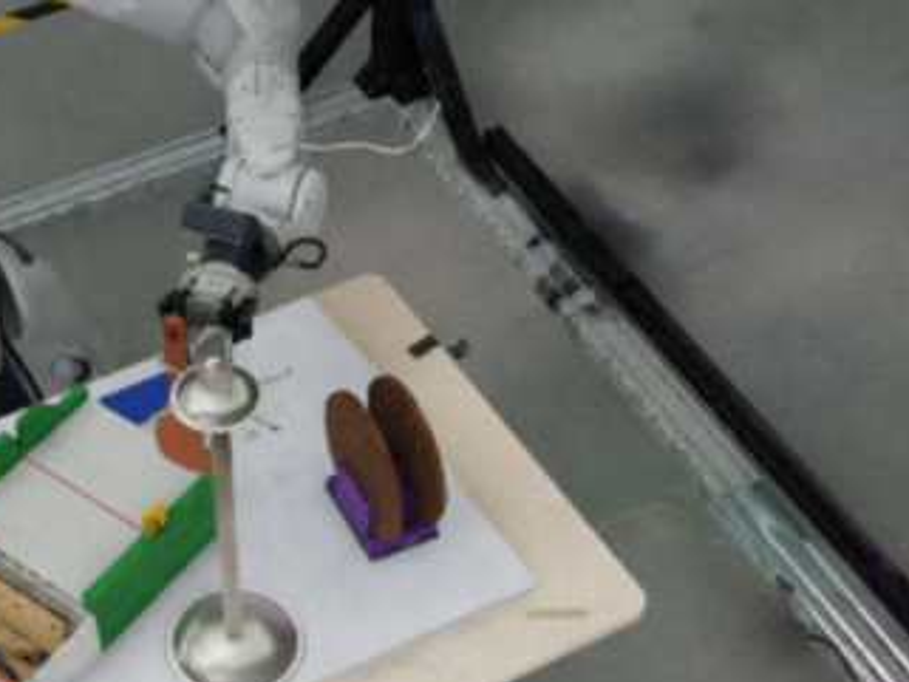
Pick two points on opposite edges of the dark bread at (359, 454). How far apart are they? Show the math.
Real size ≈ 16.9 cm
Edges: (330, 396), (399, 533)
Size in the image = sqrt((399 - 330)^2 + (533 - 396)^2) = 153 px
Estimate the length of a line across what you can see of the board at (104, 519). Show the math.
Real size ≈ 24.6 cm
Edges: (0, 433), (175, 578)
Size in the image = sqrt((175 - 0)^2 + (578 - 433)^2) = 227 px
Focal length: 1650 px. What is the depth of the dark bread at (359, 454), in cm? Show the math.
Distance from the camera = focal length * real size / size in the image = 1650 * 16.9 / 153 = 182.3 cm
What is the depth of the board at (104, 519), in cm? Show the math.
Distance from the camera = focal length * real size / size in the image = 1650 * 24.6 / 227 = 178.8 cm
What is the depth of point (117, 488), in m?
1.793
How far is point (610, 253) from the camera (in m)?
2.943
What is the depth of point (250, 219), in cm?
150.2
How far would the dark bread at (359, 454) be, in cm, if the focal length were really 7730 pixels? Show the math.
Distance from the camera = focal length * real size / size in the image = 7730 * 16.9 / 153 = 853.8 cm
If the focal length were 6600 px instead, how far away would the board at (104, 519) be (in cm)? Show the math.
Distance from the camera = focal length * real size / size in the image = 6600 * 24.6 / 227 = 715.2 cm
